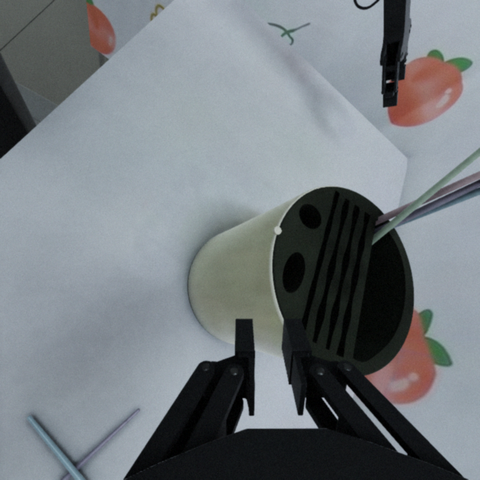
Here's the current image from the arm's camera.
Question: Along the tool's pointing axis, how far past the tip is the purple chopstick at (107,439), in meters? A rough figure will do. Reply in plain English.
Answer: Only counting the approach direction, the purple chopstick at (107,439) is forward of the fingertip plane by 0.08 meters.

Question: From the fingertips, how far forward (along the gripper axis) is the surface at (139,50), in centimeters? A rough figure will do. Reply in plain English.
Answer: Projected onto the approach axis, the distance from the fingertips to the surface at (139,50) comes to 36 centimeters.

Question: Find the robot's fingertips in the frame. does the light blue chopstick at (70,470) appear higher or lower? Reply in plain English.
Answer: The light blue chopstick at (70,470) is lower in the frame.

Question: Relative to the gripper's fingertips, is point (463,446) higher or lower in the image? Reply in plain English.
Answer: Point (463,446) is lower in the image.

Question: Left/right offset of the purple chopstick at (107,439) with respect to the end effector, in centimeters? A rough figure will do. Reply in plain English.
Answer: The arm's lateral step to align the jaws with the purple chopstick at (107,439) is 15 centimeters to the left.

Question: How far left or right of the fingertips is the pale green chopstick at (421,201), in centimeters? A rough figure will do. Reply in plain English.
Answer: Laterally, the pale green chopstick at (421,201) lies away from the gripper tips by 11 centimeters to the right.

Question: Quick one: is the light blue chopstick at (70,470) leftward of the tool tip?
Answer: Yep.

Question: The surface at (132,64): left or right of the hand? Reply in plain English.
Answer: Horizontally, the surface at (132,64) is offset from the gripper to the left.

